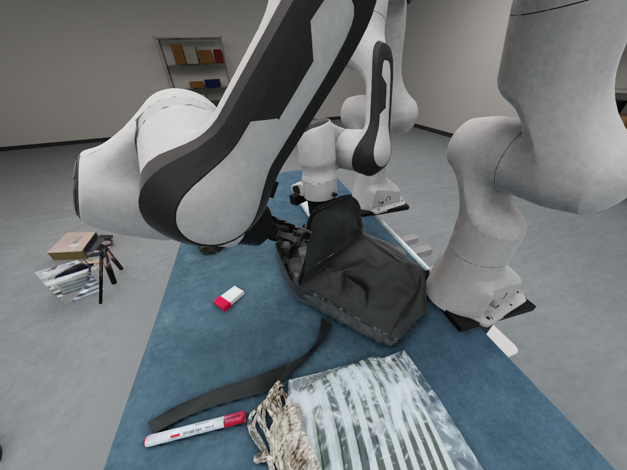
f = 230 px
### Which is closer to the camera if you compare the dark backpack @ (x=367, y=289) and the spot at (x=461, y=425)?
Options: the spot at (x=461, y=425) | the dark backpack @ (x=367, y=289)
the spot at (x=461, y=425)

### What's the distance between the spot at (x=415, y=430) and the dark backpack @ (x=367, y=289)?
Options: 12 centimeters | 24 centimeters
24 centimeters

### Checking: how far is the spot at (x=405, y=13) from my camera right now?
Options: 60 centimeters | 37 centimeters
60 centimeters

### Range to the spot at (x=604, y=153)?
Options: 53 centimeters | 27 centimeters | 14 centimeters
27 centimeters

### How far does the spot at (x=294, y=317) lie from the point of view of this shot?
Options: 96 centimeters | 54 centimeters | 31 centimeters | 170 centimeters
54 centimeters

